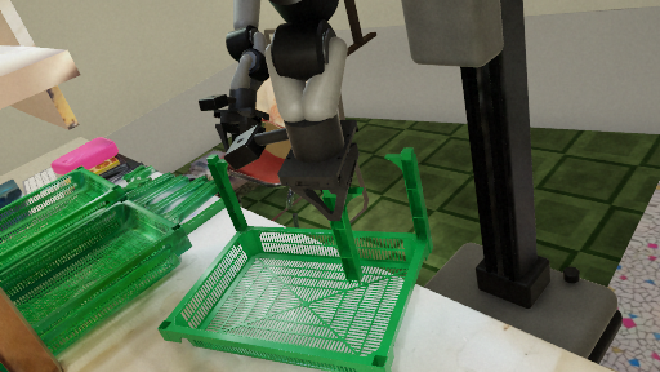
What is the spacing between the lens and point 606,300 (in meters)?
1.30

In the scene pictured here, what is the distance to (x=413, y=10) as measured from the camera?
94.3 centimetres

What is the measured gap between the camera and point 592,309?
1.29 m

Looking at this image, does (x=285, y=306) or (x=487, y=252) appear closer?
(x=285, y=306)

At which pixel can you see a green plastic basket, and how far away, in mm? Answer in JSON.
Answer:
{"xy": [232, 342], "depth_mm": 720}

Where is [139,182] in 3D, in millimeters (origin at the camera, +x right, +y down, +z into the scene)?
(-517, -9, 1362)

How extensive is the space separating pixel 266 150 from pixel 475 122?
1061mm

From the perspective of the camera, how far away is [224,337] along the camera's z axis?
728 mm

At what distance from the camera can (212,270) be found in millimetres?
876

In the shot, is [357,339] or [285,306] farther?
[285,306]

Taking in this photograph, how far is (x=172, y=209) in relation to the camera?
117.9 centimetres

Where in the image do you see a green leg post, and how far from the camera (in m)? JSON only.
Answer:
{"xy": [352, 255], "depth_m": 0.637}

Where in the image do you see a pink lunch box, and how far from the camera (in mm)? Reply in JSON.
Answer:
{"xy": [93, 151], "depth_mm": 1446}

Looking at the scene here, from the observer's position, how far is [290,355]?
0.68 metres

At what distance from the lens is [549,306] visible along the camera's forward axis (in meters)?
1.32

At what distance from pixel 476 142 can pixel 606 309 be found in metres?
0.58

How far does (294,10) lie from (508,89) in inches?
28.11

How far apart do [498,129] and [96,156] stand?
109.5 cm

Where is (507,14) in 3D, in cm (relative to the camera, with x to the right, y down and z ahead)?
(34.9, -33.7, 98.8)

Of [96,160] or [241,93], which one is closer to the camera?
[241,93]
